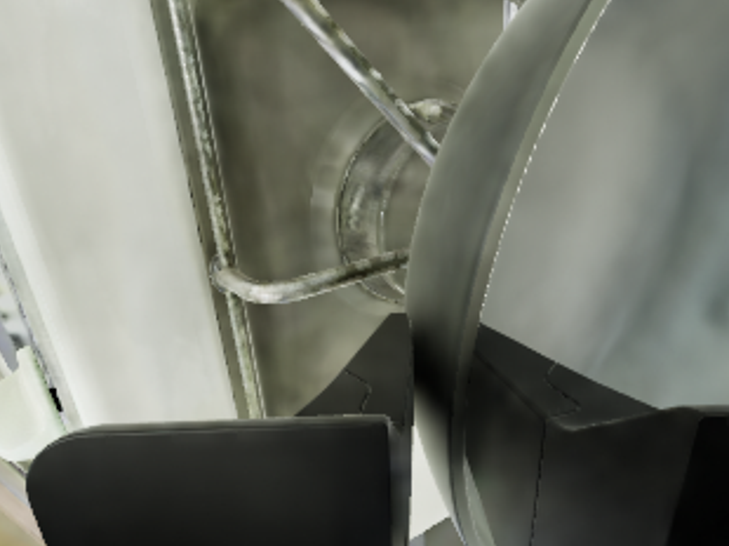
**Between the spot at (x=445, y=189) and the spot at (x=565, y=215), which is further from where the shot was taken?**
spot at (x=565, y=215)

**Of the spot at (x=417, y=31) and the spot at (x=483, y=140), which is a longer way from the camera?**
spot at (x=417, y=31)

**distance from the spot at (x=417, y=31) to the spot at (x=502, y=504) (centimeters)?**
19.3

**Do you think the spot at (x=657, y=394) or the spot at (x=121, y=365) is closer to the camera?**
spot at (x=121, y=365)

**how far away is the spot at (x=502, y=504) from the camera in this shot
In centimeters, please.**
7.5

